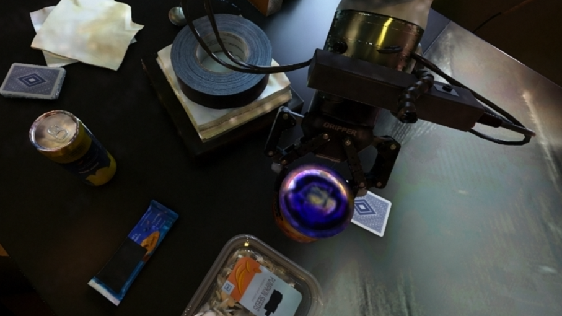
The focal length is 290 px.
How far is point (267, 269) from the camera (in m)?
0.37
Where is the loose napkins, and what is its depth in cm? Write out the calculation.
Location: (88, 21)
Edge pixels: (48, 16), (129, 42)
Apparent size = sqrt((129 - 48)^2 + (42 - 16)^2) = 85 px
Actual size ≈ 16.5 cm
Distance = focal length * actual size / apparent size = 290 * 16.5 / 85 = 56.3 cm
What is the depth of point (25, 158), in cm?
46.5
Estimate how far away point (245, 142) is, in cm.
50.7
